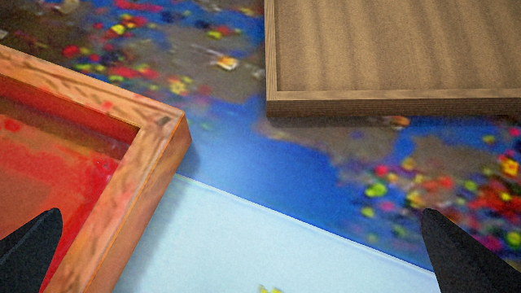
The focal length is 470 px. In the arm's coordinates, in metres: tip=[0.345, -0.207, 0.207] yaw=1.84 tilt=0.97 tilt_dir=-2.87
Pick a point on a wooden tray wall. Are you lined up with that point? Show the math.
Wooden tray wall: at (376, 102)
Where the gripper would land, going straight down: below the image
Offset right in the image ≈ 0.092 m
Offset up in the image ≈ 0.148 m
Image right, in the arm's axes = (cos(yaw), sin(yaw)) = (cos(1.84), sin(1.84)) = (-0.266, 0.964)
Image up, in the arm's axes = (-sin(yaw), cos(yaw)) = (-0.964, -0.266)
Move = offset right · image right + offset up · image up = 0.092 · (-0.266, 0.964) + 0.148 · (-0.964, -0.266) = (-0.167, 0.049) m
New position = tip + move = (0.345, -0.207) + (-0.167, 0.049) = (0.178, -0.158) m
Length of the move = √((-0.167)² + 0.049²) = 0.174 m
Lined up (within 0.02 m)? 0.174 ≥ 0.02, so no
